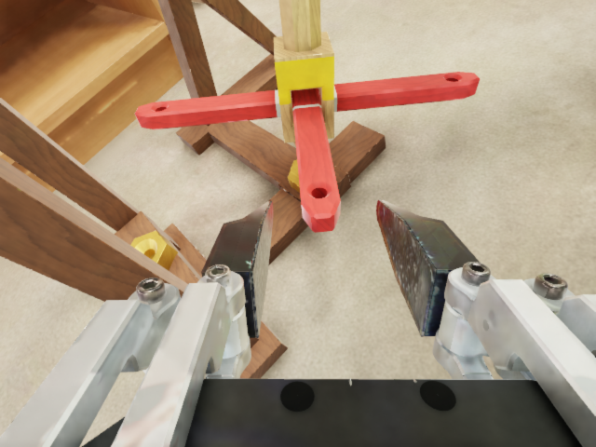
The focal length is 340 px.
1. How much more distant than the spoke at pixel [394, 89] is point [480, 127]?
6.5 centimetres
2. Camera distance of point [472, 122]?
28.9 centimetres
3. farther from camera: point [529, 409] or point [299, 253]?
point [299, 253]
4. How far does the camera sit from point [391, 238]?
11.4 centimetres
